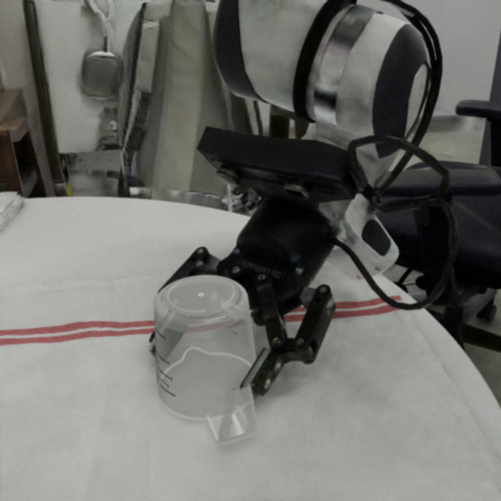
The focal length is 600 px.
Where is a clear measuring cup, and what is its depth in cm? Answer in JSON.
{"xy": [206, 384], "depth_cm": 43.3}
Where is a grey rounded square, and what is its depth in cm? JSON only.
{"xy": [100, 72], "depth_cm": 118.7}
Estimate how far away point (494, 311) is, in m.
1.872
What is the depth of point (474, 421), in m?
0.443
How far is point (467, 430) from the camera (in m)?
0.437
